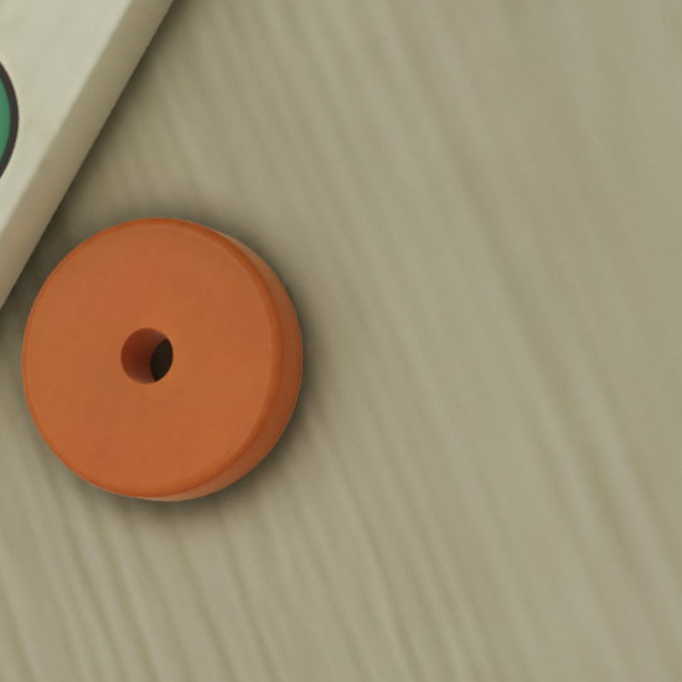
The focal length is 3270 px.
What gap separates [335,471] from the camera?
0.43 metres

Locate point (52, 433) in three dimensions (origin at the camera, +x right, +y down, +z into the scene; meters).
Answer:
(-0.038, 0.012, 0.433)

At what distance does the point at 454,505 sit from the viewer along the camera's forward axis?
42.6 centimetres

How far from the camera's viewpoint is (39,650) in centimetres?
44.2

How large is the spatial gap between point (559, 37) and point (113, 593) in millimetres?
95

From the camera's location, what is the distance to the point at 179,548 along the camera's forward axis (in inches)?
17.21

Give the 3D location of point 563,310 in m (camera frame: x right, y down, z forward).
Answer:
(0.029, -0.004, 0.424)

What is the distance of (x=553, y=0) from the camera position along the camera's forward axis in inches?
16.87

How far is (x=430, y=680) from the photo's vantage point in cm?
42.4

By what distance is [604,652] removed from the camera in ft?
1.37

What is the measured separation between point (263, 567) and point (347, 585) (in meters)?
0.01

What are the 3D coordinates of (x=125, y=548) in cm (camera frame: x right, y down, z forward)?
(-2.9, 2.8, 44.0)

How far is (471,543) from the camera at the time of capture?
0.42 meters

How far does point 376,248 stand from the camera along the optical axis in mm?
433
